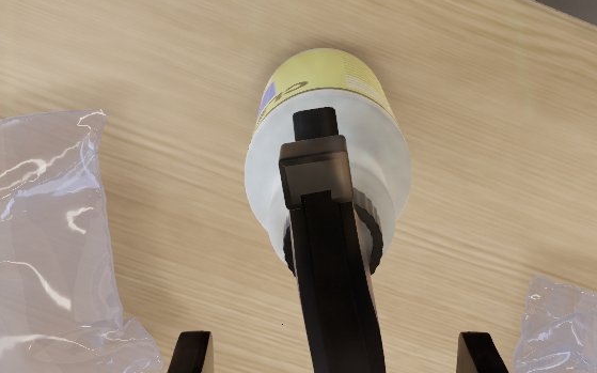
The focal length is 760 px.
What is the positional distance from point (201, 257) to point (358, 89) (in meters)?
0.181

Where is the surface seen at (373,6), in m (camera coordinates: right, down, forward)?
(0.040, -0.096, 0.406)

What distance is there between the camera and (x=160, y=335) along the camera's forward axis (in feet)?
1.553

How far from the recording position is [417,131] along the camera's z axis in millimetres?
429

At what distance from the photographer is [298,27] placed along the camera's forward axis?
41.0 cm

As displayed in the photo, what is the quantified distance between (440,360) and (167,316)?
173mm

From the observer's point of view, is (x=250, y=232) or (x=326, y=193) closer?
(x=326, y=193)

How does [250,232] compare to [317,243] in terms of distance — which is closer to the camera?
[317,243]

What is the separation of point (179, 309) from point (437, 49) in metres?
0.217

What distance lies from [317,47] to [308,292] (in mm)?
247

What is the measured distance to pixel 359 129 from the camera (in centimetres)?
28.5

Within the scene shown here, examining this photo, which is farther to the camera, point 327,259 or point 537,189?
point 537,189

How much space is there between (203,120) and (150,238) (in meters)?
0.080

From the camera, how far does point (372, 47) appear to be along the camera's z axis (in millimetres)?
413

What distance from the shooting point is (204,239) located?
452 mm

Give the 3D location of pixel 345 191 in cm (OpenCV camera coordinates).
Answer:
(1.1, 0.1, 17.8)

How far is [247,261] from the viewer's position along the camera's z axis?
45.6 cm

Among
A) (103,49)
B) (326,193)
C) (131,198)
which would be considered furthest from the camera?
(131,198)

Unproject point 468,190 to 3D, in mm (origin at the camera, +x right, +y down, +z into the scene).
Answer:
(98, 2, 440)

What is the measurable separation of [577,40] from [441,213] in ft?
0.397

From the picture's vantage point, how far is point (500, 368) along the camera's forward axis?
15.8 cm

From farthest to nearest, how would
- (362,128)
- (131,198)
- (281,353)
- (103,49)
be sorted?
1. (281,353)
2. (131,198)
3. (103,49)
4. (362,128)

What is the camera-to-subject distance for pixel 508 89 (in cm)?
42.0
